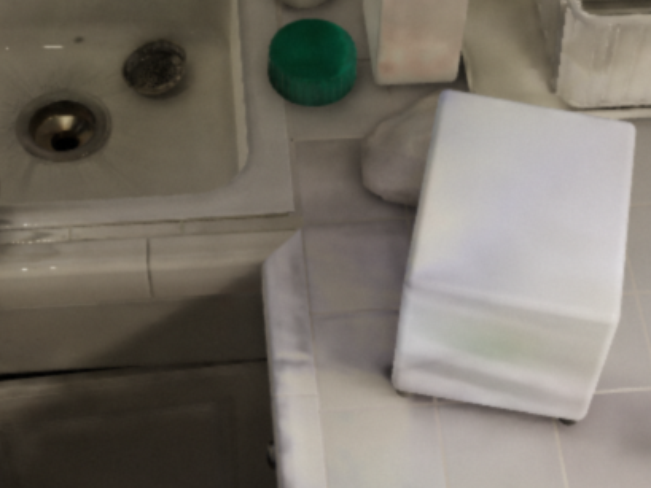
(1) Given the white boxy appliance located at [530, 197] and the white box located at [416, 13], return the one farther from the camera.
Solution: The white box.
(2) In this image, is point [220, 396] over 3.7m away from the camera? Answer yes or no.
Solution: No.
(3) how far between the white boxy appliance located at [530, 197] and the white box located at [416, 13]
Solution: 0.33m.
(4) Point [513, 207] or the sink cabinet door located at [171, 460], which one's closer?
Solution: Point [513, 207].
